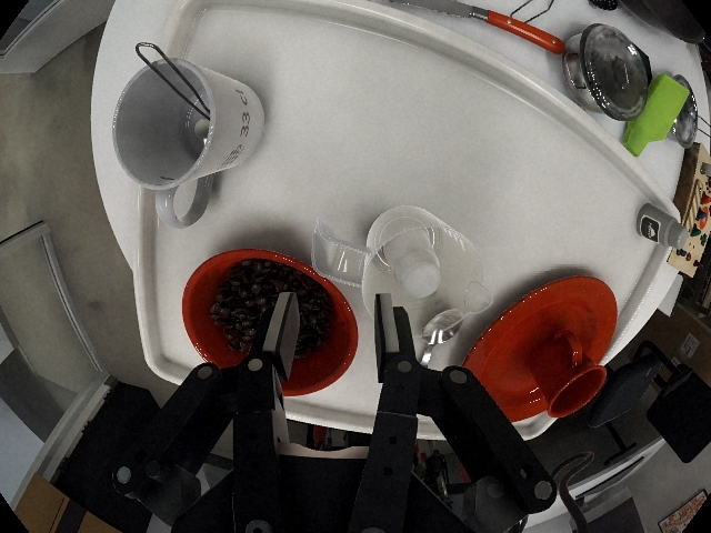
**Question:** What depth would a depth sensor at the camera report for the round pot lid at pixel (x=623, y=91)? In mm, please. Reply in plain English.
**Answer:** I'd estimate 154mm.

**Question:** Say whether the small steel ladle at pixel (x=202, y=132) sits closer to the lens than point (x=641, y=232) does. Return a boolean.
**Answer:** true

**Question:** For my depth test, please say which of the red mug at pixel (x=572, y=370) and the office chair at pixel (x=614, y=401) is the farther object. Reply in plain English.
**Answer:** I think the office chair.

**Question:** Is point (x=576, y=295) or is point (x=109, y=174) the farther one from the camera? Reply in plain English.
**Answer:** Point (x=576, y=295) is further.

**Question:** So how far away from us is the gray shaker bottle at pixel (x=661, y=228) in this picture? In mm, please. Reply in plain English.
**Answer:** Depth: 204mm.

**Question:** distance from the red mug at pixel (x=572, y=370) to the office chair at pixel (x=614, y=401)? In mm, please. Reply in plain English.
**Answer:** They're about 1223mm apart.

